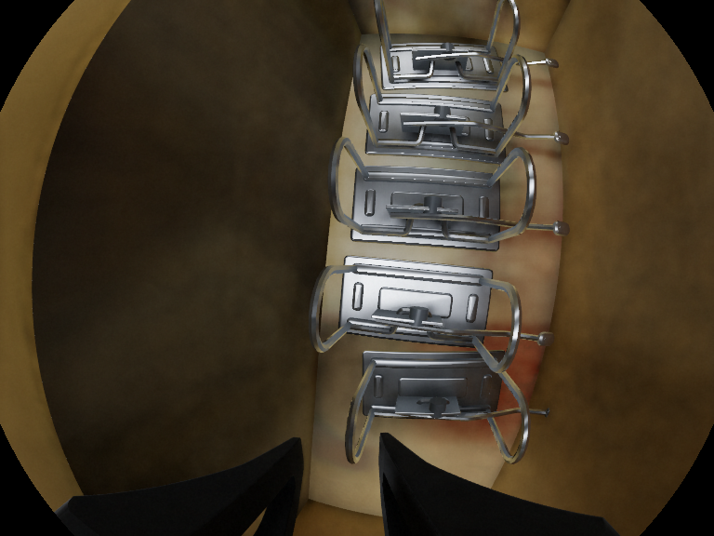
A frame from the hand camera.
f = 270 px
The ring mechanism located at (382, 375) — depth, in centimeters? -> roughly 14 centimeters
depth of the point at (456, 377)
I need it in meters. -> roughly 0.13 meters
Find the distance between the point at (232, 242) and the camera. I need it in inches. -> roughly 3 inches
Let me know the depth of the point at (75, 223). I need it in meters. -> roughly 0.03 meters
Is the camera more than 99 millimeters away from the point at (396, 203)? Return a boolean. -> true
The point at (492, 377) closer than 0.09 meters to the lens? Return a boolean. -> false
